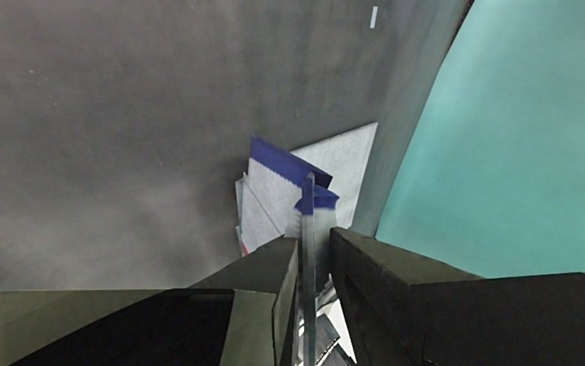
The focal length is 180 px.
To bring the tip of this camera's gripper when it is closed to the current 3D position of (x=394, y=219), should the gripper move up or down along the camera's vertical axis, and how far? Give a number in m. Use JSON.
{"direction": "down", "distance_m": 0.097}

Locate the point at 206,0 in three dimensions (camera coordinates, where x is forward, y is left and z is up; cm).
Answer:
(12.3, 5.8, 12.3)

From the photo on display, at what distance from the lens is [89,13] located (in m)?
0.10

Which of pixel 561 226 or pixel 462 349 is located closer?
pixel 462 349

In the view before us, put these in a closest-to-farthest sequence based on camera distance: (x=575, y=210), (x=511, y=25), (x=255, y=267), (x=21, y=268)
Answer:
1. (x=255, y=267)
2. (x=21, y=268)
3. (x=511, y=25)
4. (x=575, y=210)

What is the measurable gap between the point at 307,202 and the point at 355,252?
0.02m

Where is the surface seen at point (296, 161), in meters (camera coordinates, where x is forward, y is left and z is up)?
(0.106, -0.002, 0.013)

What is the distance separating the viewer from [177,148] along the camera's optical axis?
152 mm

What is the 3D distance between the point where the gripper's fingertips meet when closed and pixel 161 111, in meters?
0.14

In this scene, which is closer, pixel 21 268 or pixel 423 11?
pixel 21 268

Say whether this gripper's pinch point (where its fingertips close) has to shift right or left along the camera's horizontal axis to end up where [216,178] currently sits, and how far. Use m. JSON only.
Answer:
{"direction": "left", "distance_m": 0.087}

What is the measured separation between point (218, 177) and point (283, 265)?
0.542 feet

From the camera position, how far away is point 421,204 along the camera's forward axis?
56.1cm

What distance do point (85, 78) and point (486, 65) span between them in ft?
1.95

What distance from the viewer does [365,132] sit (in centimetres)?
32.0

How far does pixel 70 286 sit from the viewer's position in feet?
0.49

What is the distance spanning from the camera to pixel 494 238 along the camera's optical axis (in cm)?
45.8

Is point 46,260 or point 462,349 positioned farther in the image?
point 46,260

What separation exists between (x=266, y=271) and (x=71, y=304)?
31mm

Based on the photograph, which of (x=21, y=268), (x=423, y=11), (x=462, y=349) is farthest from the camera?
(x=423, y=11)

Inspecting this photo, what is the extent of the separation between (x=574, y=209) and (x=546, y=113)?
0.19 meters

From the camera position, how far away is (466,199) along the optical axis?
47.4 cm

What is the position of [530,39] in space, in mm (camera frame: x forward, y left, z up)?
(317, -413, 249)

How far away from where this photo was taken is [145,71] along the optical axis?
0.393 ft

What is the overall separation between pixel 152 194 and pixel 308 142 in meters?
0.18

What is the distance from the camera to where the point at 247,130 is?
0.18 metres

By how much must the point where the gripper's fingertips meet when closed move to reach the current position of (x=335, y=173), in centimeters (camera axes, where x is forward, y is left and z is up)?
(23.6, -6.6, 4.6)
